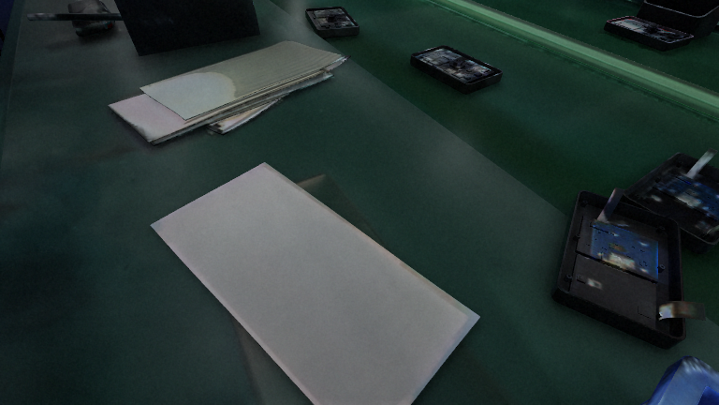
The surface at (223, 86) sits 47.2 centimeters from the camera.
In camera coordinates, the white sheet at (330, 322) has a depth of 24.5 centimeters.
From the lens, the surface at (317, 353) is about 22.9 centimeters away.
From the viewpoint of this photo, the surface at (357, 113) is 44.4 centimeters away.
